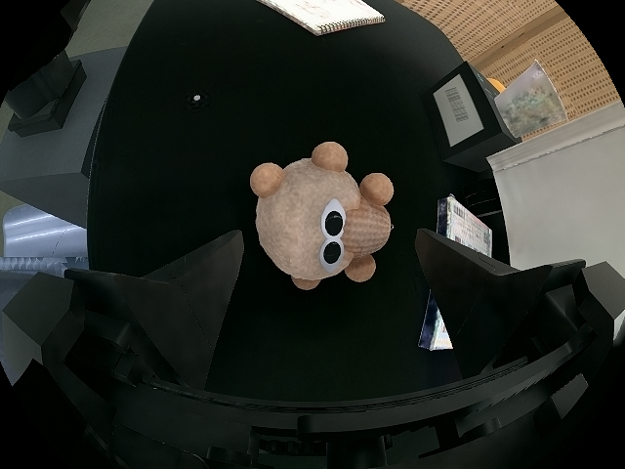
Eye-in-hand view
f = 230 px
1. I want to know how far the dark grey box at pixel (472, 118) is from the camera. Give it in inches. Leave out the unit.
7.4
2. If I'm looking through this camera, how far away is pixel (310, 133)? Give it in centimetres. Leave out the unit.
17.2
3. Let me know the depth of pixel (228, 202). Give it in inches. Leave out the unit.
5.5
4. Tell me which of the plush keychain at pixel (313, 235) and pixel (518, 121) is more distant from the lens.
pixel (518, 121)
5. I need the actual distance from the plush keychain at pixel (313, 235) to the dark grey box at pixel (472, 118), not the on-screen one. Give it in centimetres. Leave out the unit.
22.9
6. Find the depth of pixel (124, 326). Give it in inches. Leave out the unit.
1.6
